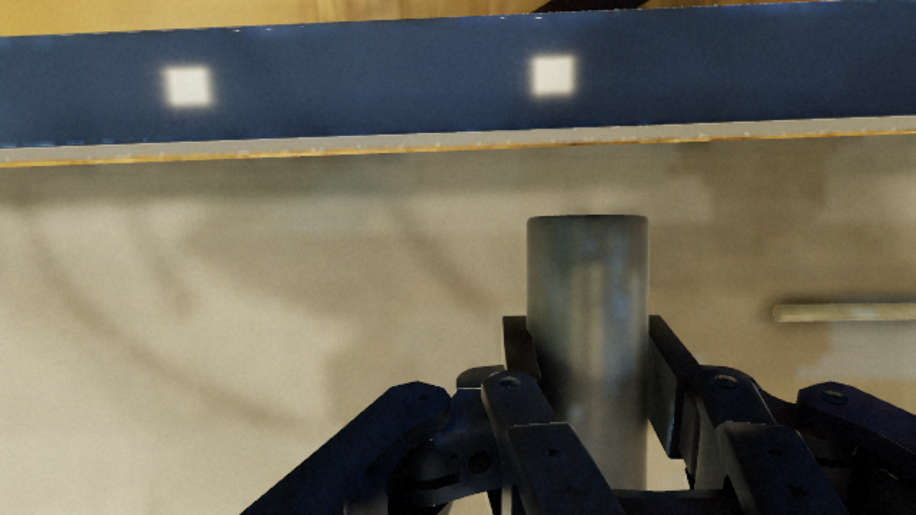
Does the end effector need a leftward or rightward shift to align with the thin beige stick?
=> Right
